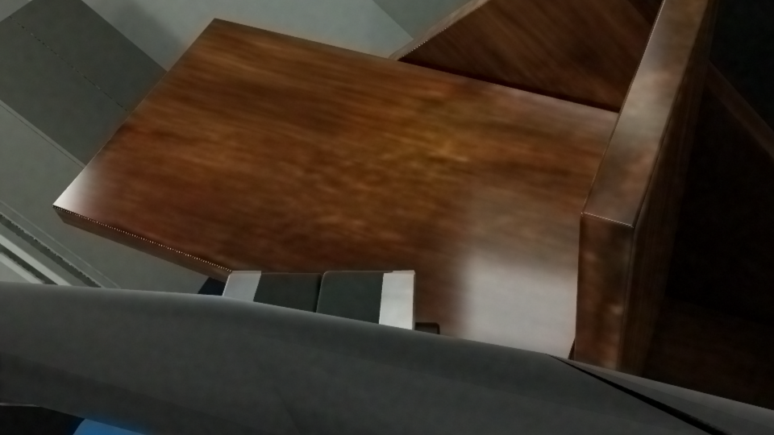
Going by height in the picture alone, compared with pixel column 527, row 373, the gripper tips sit higher.
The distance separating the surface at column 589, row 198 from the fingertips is 105 millimetres.
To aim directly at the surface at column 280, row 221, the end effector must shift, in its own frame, down.
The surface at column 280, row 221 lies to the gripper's left.
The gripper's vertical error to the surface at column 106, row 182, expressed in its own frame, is 115 millimetres down.
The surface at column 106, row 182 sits 288 millimetres from the gripper's fingertips.
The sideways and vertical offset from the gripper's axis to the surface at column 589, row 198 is 61 millimetres right and 30 millimetres down.
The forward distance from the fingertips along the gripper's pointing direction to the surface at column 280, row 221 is 197 millimetres.
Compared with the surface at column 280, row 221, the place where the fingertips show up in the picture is lower.
